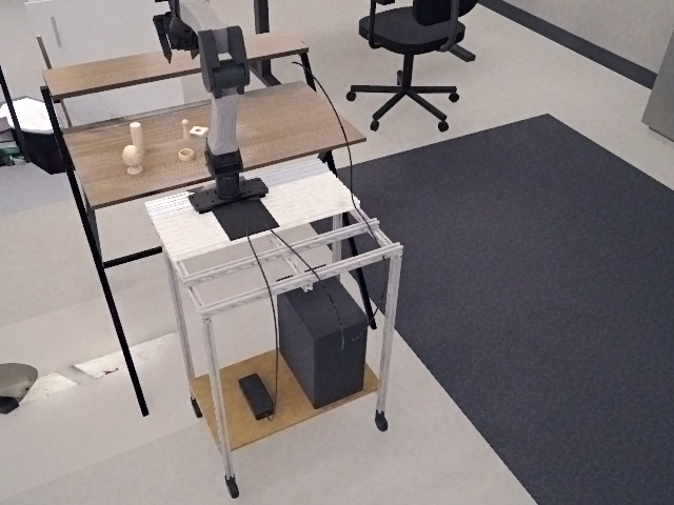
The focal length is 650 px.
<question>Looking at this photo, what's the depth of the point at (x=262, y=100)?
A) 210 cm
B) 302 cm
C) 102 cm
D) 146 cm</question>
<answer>A</answer>
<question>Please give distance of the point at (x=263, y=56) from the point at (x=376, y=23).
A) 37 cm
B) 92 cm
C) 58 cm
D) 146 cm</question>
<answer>D</answer>
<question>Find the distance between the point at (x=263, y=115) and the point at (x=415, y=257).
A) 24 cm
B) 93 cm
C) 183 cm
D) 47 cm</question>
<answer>B</answer>
